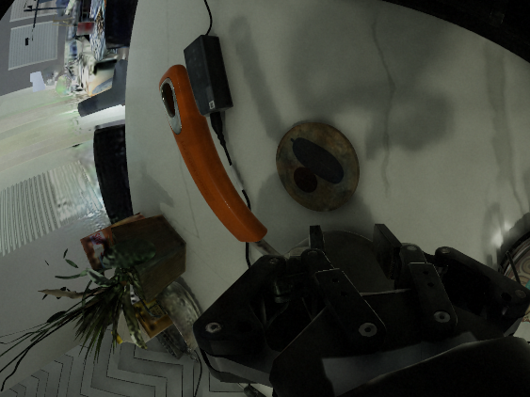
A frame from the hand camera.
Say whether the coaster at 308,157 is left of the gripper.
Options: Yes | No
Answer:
Yes
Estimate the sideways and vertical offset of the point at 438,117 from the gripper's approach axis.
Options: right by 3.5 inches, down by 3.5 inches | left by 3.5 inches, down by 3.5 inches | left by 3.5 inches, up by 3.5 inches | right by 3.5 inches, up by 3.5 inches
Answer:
right by 3.5 inches, up by 3.5 inches
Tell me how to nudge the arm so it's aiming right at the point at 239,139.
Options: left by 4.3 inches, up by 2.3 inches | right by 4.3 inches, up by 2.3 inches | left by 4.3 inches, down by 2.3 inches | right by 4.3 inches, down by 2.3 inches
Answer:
left by 4.3 inches, up by 2.3 inches
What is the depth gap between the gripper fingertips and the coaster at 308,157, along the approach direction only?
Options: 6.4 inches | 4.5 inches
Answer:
4.5 inches
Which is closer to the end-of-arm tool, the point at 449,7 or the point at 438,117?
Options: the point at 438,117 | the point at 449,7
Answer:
the point at 438,117
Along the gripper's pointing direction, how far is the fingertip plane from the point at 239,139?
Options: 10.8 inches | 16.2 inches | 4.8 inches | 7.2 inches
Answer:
7.2 inches
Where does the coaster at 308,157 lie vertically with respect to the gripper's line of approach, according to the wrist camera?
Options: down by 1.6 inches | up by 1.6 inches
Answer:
up by 1.6 inches
